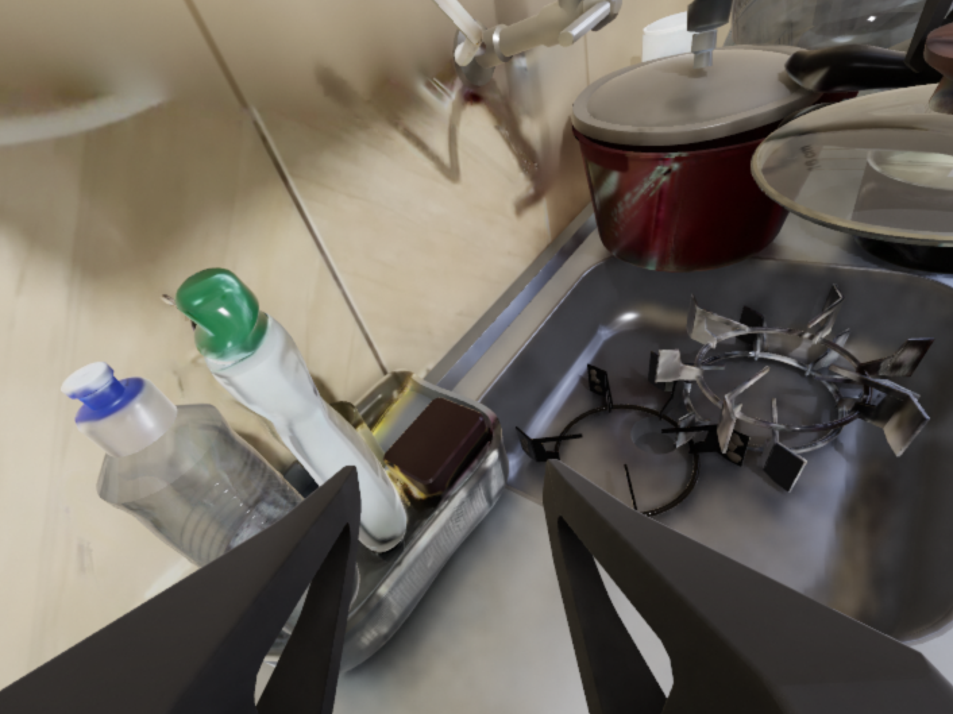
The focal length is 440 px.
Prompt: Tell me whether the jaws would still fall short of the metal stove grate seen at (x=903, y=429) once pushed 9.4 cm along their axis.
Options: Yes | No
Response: Yes

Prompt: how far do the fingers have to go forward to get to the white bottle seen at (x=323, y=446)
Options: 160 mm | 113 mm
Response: 113 mm

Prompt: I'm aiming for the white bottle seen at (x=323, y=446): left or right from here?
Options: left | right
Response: left

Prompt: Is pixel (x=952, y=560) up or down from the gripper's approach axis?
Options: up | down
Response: down

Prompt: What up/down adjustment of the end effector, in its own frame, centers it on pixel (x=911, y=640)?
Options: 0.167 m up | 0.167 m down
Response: 0.167 m down

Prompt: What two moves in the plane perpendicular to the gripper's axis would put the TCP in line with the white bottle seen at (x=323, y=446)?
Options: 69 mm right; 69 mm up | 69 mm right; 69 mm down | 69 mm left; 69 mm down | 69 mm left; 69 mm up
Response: 69 mm left; 69 mm down

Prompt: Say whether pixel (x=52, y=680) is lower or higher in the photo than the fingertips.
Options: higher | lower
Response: lower

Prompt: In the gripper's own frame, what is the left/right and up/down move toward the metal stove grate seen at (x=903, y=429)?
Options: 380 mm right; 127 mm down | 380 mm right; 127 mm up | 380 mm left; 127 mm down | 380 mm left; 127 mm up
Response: 380 mm right; 127 mm down

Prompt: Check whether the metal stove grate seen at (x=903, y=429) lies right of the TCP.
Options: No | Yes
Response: Yes

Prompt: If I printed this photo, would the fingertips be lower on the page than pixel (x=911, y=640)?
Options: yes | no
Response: no

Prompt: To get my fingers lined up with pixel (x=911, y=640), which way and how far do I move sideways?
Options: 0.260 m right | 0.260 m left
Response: 0.260 m right

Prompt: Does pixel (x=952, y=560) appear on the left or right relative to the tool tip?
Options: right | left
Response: right

